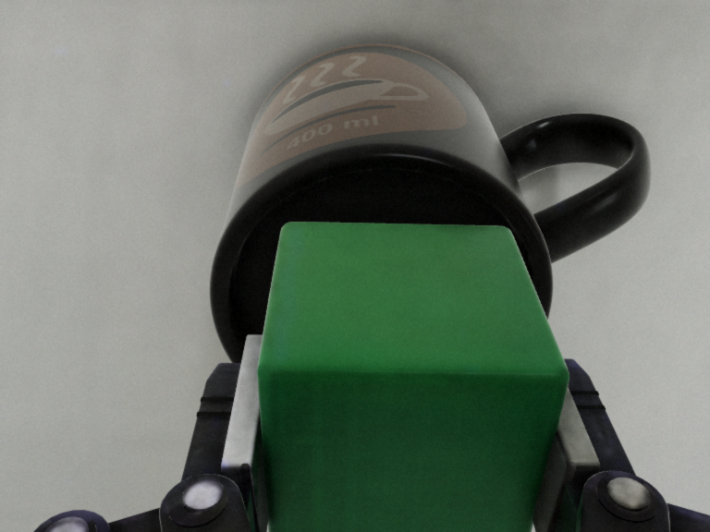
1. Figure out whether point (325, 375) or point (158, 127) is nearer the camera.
Point (325, 375)
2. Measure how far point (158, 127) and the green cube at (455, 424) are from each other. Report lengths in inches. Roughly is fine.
Approximately 7 inches
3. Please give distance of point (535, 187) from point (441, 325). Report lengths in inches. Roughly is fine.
Approximately 6 inches
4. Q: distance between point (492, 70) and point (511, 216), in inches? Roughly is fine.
Approximately 4 inches
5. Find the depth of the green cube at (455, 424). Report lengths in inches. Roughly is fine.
Approximately 4 inches
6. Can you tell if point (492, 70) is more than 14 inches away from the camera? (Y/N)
N
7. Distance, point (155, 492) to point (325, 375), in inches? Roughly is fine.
Approximately 11 inches
